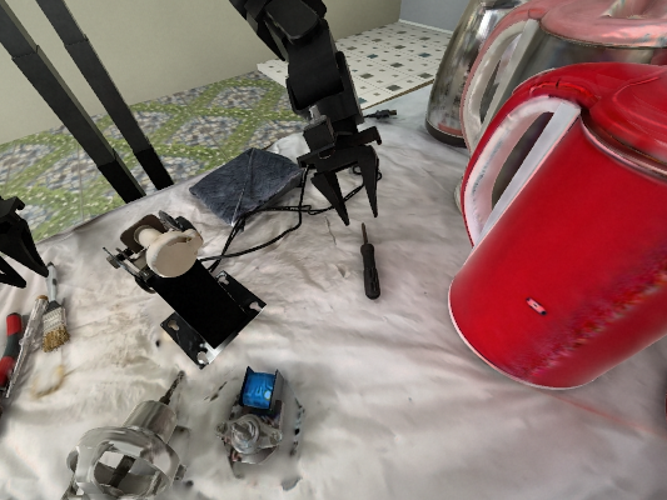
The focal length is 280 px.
> Work out whether the paint brush at <55, 310> or the black bracket assembly at <203, 323> is the more distant one.
Looks like the paint brush.
> Work out whether the small blue coil motor at <243, 441> or point <483, 111> is the more distant one.
Looks like point <483, 111>.
> Work out whether point <531, 71> or the red kettle at <552, 250> is the more distant one.
Looks like point <531, 71>.
> Work out whether the grey cloth at <244, 189> or the silver rotor at <135, 440> is the more distant one.
Looks like the grey cloth.
> Work out whether point <499, 134> or point <568, 228> is the more distant one.
Looks like point <499, 134>.
> Range to point <592, 25>?
Close to 268 millimetres.
